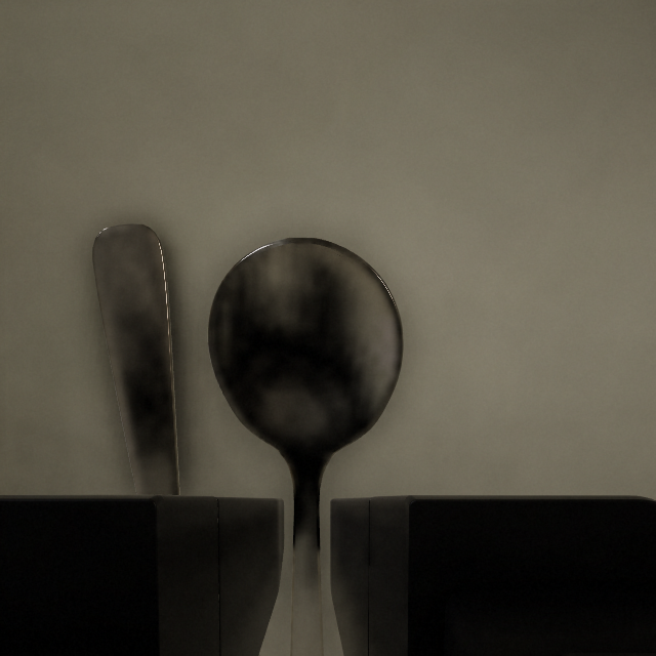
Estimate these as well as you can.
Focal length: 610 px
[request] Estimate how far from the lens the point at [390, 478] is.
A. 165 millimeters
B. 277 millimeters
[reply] A.
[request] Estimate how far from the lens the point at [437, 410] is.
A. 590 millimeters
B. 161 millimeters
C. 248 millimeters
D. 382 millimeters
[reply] B.
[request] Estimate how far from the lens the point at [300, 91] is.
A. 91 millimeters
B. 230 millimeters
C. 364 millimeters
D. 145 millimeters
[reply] D.
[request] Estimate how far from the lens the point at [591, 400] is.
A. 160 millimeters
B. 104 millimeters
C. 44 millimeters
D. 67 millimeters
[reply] A.
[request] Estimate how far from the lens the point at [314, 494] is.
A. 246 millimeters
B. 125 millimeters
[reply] B.
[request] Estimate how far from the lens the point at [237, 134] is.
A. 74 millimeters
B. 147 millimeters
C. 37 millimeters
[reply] B.
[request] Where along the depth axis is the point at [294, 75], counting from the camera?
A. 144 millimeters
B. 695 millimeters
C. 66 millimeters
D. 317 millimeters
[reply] A.
